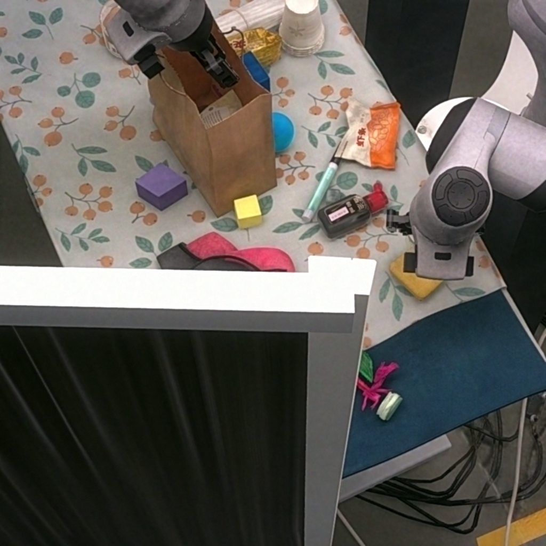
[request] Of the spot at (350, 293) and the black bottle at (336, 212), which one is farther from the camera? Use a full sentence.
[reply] In terms of distance to the camera, between the black bottle at (336, 212) and the spot at (350, 293) the larger belongs to the black bottle at (336, 212).
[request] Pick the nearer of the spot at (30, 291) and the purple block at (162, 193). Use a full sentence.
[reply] Between the spot at (30, 291) and the purple block at (162, 193), the lens is nearest to the spot at (30, 291).
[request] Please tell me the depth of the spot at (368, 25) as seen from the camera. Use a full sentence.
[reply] The range from the camera to the spot at (368, 25) is 2.47 m.
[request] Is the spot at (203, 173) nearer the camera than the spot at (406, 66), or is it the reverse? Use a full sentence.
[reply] Out of the spot at (203, 173) and the spot at (406, 66), closest to the camera is the spot at (203, 173).
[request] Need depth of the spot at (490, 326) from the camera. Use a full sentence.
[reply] The distance between the lens and the spot at (490, 326) is 1.83 m.
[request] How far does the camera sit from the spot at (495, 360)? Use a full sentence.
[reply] The spot at (495, 360) has a depth from the camera of 1.80 m.
